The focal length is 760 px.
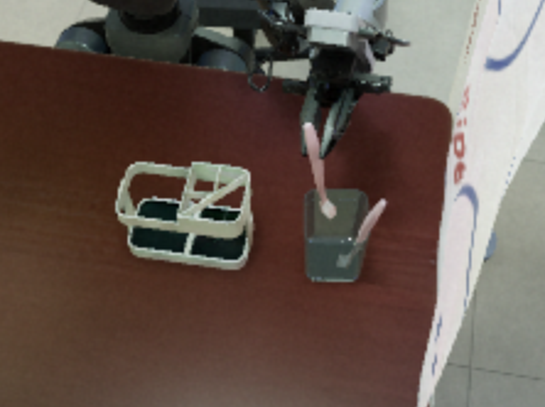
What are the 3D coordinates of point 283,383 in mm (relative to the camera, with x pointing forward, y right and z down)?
(867, 13, 208)

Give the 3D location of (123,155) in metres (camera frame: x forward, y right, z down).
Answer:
(1.058, -0.205, -0.065)

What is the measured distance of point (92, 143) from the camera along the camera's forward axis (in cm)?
107.1

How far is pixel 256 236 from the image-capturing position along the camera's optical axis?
980 millimetres

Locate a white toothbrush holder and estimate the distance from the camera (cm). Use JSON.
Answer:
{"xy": [202, 231], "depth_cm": 88.4}

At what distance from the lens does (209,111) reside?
1.100 meters

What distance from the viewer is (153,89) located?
112.6cm

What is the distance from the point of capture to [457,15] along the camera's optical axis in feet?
7.446

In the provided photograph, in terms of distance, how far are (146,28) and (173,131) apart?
19.5 centimetres

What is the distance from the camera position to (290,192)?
1018 mm

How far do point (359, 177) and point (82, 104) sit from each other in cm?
41.5

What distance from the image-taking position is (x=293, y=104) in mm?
1106

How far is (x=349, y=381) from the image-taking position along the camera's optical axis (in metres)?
0.867
